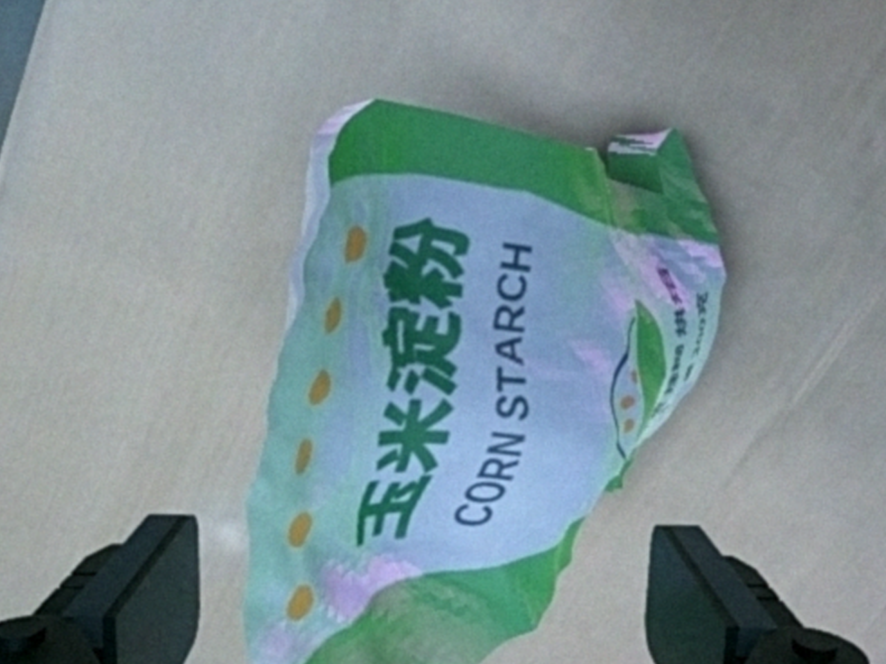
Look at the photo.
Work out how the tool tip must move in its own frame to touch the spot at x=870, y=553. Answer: right 183 mm, then down 90 mm, then forward 206 mm
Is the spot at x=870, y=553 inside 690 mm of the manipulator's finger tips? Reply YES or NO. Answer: YES
